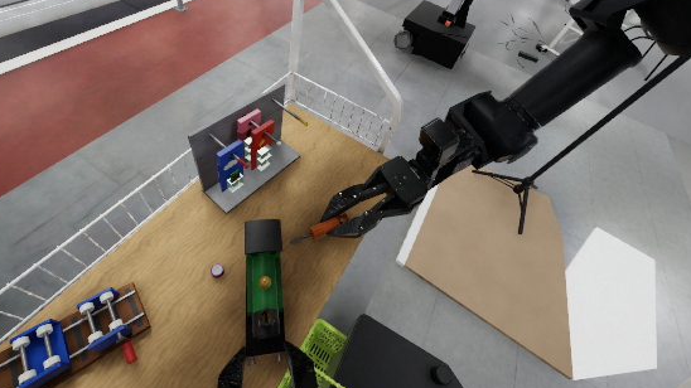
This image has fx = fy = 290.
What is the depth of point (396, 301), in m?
1.373
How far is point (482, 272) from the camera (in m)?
1.514
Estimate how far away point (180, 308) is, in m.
0.401
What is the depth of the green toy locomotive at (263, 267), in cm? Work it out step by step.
Physical span ≈ 13.8 cm
Edges: (263, 219), (265, 337)
Span in the image = √((265 − 263)² + (337 − 219)²) = 118 px
Distance from the camera = focal length × physical span ÷ span in the image = 290 × 13.8 ÷ 118 = 33.9 cm
